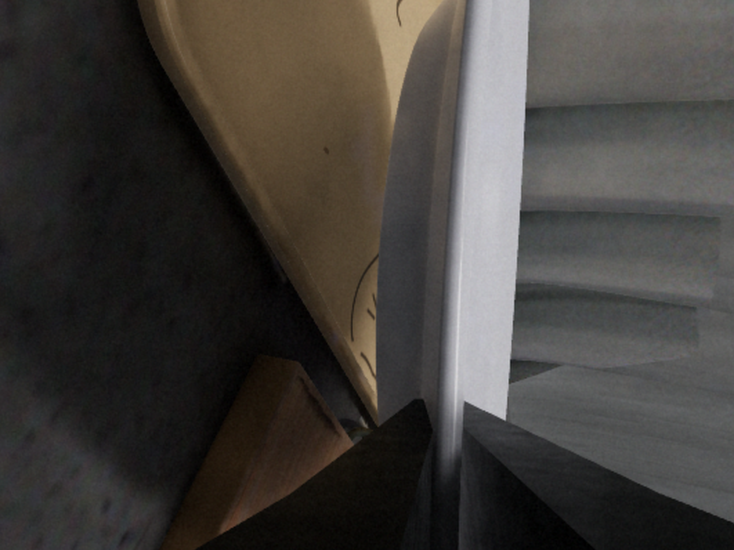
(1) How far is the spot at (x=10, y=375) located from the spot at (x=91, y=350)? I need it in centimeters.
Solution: 2.0 centimeters
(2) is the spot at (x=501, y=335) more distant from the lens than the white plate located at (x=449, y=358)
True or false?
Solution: true
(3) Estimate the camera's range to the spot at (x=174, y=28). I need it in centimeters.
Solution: 13.0 centimeters
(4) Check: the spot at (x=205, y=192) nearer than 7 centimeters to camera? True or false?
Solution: false
